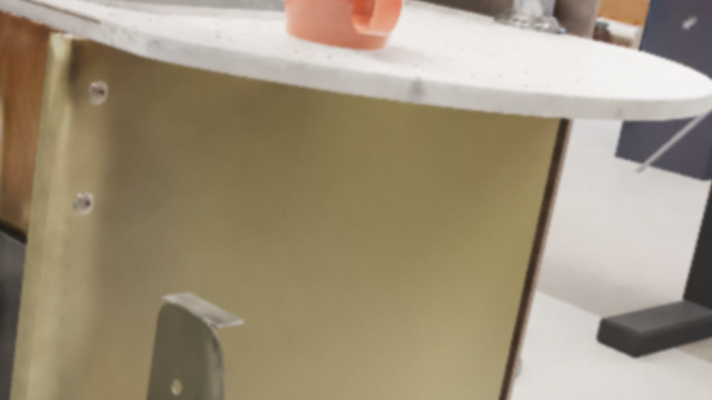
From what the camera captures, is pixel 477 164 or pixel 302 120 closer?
pixel 302 120

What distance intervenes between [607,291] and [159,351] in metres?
1.857

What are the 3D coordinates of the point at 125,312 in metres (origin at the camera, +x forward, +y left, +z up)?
(0.544, 0.104, -0.051)

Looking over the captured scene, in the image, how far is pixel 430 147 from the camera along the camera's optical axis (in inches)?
26.95

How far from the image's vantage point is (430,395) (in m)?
0.762

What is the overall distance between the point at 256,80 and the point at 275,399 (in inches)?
7.12

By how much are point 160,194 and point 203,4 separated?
0.213 meters

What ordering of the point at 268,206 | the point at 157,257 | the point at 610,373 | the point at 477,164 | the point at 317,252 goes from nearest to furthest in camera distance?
1. the point at 157,257
2. the point at 268,206
3. the point at 317,252
4. the point at 477,164
5. the point at 610,373

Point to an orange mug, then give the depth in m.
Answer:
(360, 2), 0.500 m

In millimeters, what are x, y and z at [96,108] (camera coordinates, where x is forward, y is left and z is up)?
(497, 108, 38)

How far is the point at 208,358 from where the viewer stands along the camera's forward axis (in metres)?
0.482

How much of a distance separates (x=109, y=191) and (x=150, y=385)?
84 millimetres

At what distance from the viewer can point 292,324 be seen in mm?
637

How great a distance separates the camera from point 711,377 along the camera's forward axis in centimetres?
192.0

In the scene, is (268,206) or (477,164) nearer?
(268,206)

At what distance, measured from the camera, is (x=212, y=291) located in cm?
58.3

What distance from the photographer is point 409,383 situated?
2.429 feet

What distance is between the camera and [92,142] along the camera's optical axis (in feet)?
1.643
